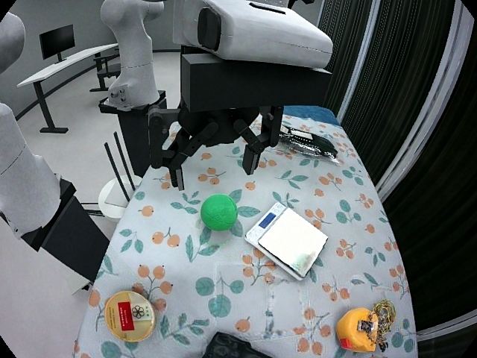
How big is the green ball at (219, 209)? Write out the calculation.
Actual size: about 5.9 cm
Endpoints: (219, 193), (219, 231)
Size in pixels = 231 - 193 = 38 px
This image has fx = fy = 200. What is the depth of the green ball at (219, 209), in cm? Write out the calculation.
Distance = focal length * actual size / size in pixels = 200 * 5.9 / 38 = 31.1 cm
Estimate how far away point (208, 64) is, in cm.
7.7
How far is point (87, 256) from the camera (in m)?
0.378
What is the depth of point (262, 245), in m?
0.304
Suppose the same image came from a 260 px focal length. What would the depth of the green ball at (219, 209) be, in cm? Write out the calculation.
Distance = focal length * actual size / size in pixels = 260 * 5.9 / 38 = 40.4 cm
